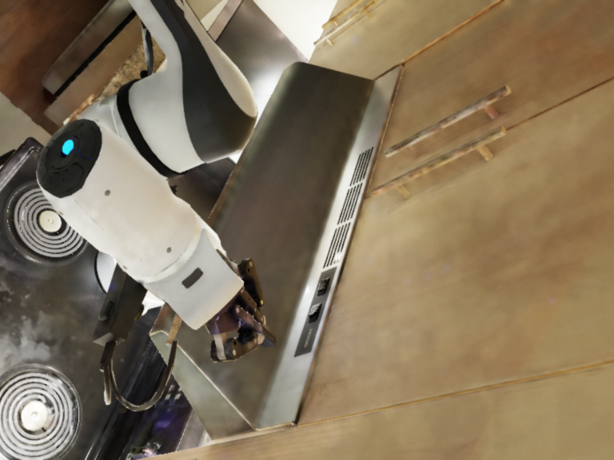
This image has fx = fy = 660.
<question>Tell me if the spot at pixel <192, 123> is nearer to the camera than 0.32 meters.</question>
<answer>no</answer>
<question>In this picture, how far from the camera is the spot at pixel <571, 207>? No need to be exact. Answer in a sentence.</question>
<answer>The camera is separated from the spot at pixel <571, 207> by 0.67 meters.</answer>
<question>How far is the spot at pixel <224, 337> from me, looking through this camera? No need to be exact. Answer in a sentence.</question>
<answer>Measured from the camera, the spot at pixel <224, 337> is 0.69 meters away.</answer>
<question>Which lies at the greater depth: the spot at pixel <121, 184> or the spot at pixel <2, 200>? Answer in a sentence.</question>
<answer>Of the spot at pixel <121, 184> and the spot at pixel <2, 200>, the one farther from the camera is the spot at pixel <2, 200>.</answer>
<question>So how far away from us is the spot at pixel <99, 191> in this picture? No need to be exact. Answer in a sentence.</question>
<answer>The spot at pixel <99, 191> has a depth from the camera of 0.52 meters.</answer>
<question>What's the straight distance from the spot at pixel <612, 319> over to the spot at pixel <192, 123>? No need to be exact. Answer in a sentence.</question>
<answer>The distance from the spot at pixel <612, 319> to the spot at pixel <192, 123> is 0.39 meters.</answer>
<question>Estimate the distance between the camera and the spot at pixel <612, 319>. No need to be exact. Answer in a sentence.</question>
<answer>Seen from the camera, the spot at pixel <612, 319> lies at a depth of 0.55 meters.</answer>
